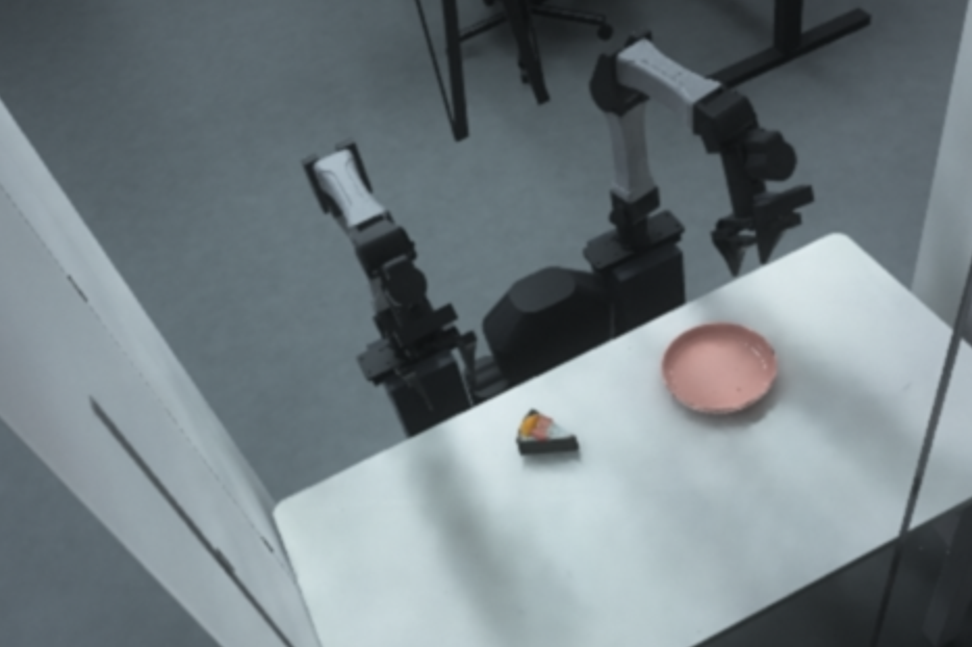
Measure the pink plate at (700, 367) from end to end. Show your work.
True size ≈ 19.8 cm
Edge pixels: (661, 368), (776, 368)
Size in the image = 776 − 661 = 115 px
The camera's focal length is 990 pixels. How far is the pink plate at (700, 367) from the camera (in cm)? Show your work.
Depth = focal length × true size ÷ size in the image = 990 × 19.8 ÷ 115 = 170.5 cm
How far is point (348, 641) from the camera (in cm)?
158.1
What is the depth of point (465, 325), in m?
2.997
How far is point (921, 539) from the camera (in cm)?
231.2
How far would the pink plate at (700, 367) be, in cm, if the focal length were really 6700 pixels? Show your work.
Depth = focal length × true size ÷ size in the image = 6700 × 19.8 ÷ 115 = 1153.6 cm
